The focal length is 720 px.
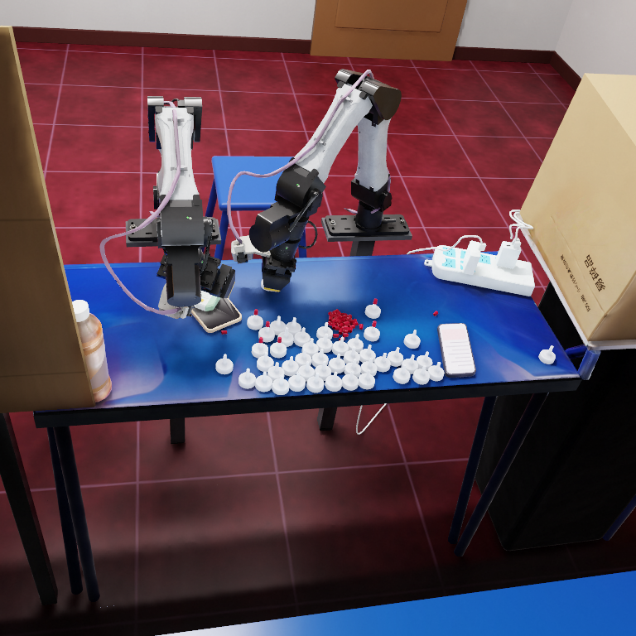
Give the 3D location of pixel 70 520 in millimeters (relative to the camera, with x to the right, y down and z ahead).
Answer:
(-571, 467, 1657)

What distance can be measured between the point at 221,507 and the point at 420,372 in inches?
35.06

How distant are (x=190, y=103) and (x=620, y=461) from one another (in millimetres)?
1323

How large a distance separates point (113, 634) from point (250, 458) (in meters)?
0.61

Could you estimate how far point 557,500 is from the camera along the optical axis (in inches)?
73.01

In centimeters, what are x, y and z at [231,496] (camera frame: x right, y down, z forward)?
(-24.7, 50.9, 204.8)

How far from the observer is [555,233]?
5.020 feet

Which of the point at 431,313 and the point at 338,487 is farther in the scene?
the point at 338,487

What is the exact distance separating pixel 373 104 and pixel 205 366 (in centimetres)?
60.4

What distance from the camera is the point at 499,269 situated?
164.0cm

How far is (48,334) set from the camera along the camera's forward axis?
3.594 feet

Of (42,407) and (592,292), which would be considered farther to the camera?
(592,292)

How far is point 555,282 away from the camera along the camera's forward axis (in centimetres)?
153.2

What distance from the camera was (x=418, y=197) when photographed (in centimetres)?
330.1

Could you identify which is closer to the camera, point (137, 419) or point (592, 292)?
point (137, 419)

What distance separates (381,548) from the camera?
1988 mm

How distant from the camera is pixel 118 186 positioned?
3068 millimetres

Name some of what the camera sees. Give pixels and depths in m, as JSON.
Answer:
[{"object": "pink white phone", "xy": [455, 332], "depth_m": 1.500}, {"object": "orange drink bottle", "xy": [101, 380], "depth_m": 1.232}, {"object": "white power strip", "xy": [518, 283], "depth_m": 1.612}, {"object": "black phone", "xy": [208, 322], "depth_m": 1.428}]
